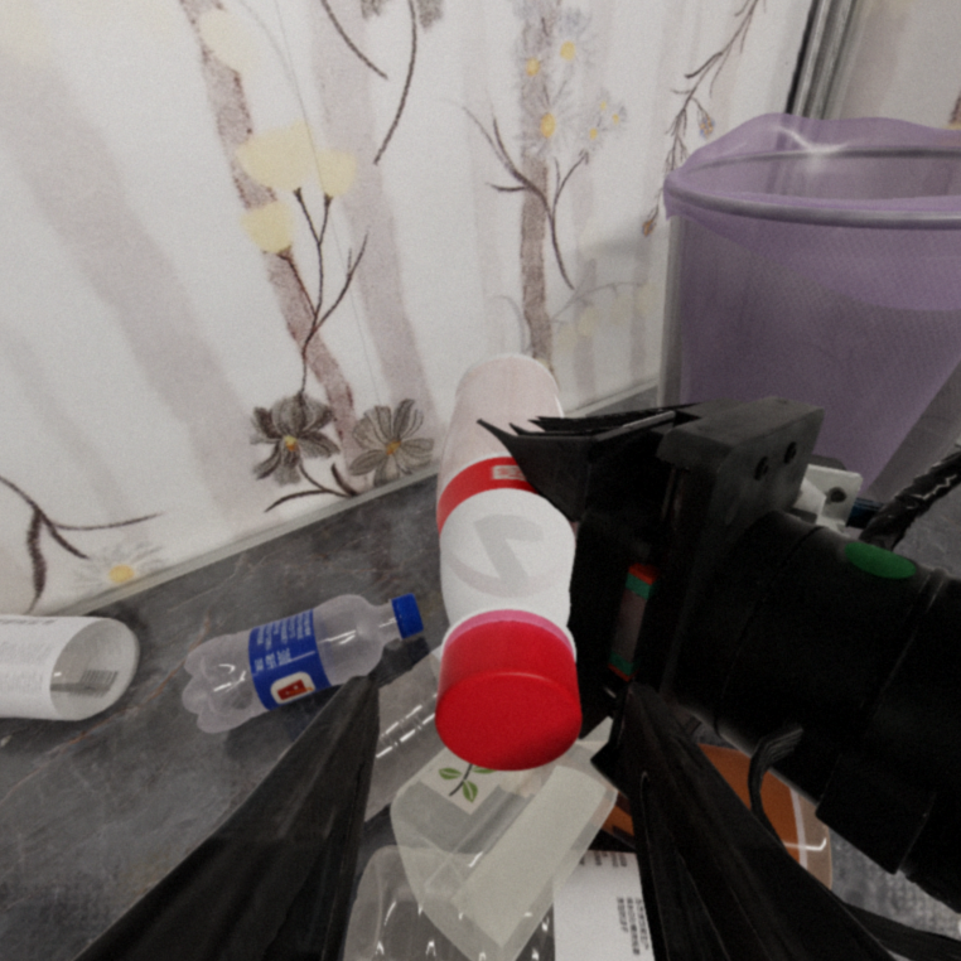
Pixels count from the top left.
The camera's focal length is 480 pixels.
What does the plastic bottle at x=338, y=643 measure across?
5.4 cm
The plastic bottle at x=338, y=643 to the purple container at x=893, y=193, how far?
55.0 cm
